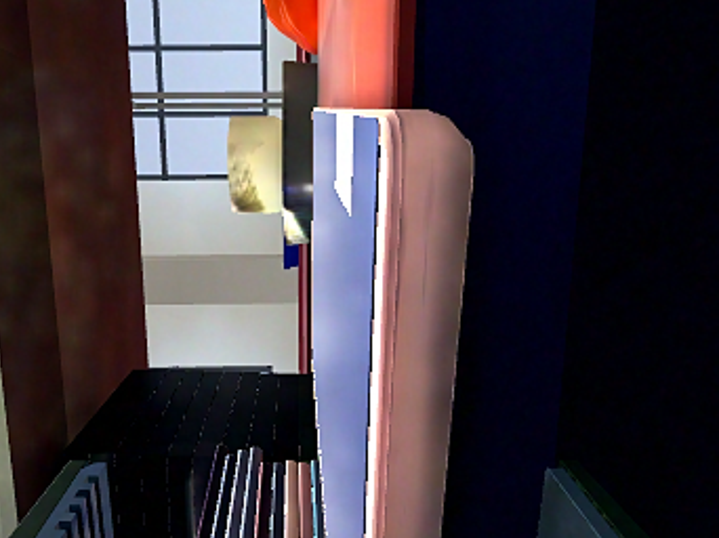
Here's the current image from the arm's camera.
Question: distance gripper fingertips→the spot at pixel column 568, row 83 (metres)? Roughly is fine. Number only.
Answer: 0.13

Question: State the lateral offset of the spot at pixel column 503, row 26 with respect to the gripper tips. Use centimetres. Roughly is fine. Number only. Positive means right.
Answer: 5

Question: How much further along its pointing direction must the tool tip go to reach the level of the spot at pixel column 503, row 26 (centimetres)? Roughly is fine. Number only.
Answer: 6

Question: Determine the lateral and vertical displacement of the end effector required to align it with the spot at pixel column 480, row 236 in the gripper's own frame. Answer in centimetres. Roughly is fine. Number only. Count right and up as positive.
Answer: (5, 5)

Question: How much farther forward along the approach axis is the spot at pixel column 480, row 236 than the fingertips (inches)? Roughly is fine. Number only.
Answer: 2

